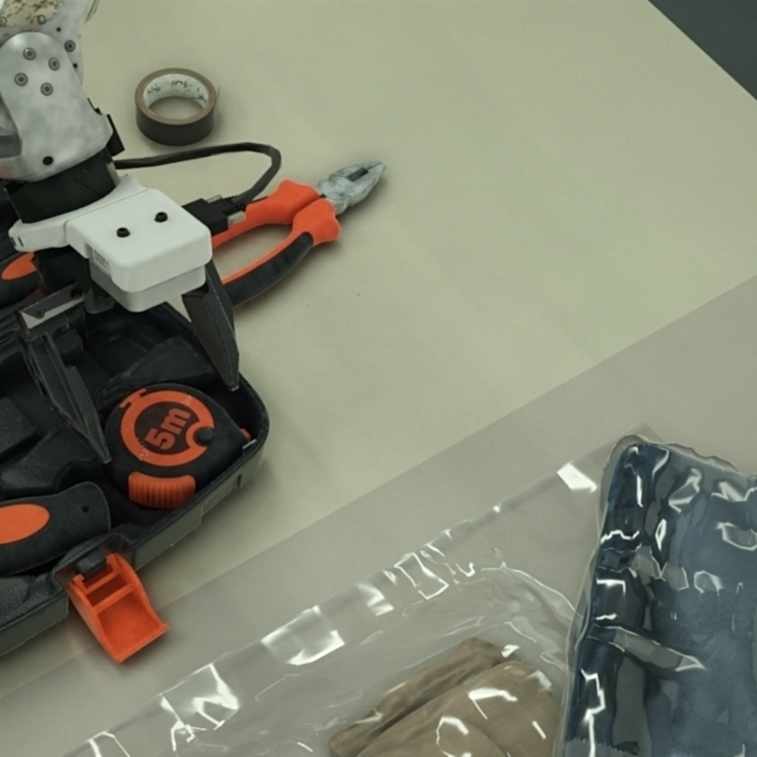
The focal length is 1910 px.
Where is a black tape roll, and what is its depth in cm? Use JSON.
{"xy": [182, 137], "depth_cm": 109.7}
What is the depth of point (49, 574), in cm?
89.1
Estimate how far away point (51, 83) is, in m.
0.852
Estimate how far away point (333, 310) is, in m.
1.038
